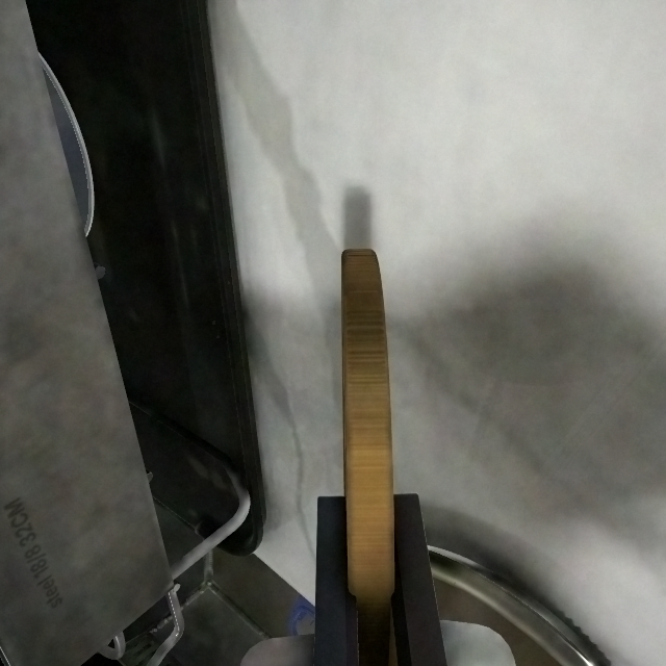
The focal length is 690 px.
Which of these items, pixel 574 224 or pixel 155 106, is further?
pixel 155 106

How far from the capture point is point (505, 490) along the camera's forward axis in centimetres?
22.4

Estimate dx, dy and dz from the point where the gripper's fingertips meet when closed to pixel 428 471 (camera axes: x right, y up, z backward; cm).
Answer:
(2.7, -1.2, -10.9)

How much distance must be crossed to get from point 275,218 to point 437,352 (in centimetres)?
7.3

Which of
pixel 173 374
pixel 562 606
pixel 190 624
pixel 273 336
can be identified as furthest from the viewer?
pixel 190 624

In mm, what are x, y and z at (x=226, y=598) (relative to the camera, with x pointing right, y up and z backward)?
(-169, -420, -1083)

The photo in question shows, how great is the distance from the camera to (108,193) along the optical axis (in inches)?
11.43

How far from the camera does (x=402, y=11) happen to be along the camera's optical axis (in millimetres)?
170

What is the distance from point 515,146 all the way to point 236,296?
132mm

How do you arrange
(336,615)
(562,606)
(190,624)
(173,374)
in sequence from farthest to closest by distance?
(190,624) > (173,374) > (562,606) > (336,615)

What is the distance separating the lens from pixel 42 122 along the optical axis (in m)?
0.168

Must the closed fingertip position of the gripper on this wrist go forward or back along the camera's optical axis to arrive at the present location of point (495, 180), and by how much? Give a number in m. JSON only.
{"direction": "forward", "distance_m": 0.038}

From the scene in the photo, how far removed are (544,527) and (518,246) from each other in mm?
96

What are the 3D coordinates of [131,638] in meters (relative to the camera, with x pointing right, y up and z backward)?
(-0.297, -0.450, -1.010)

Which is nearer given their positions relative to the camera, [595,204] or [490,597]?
[595,204]

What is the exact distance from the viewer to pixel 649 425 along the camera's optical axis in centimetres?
17.8

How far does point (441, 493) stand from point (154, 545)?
10.9 centimetres

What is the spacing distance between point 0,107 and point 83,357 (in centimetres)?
7.3

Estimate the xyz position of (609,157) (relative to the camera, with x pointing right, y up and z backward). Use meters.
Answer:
(0.062, 0.039, -0.153)

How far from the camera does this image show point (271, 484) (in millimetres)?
326

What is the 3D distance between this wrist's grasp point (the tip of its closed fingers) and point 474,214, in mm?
90

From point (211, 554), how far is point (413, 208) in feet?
3.129

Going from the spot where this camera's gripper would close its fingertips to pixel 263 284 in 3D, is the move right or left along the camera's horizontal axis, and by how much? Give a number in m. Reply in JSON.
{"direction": "left", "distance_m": 0.033}

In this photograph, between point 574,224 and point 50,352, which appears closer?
point 574,224

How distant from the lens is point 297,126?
211 millimetres

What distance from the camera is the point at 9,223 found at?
0.171 metres

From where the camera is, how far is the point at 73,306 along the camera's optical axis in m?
0.193
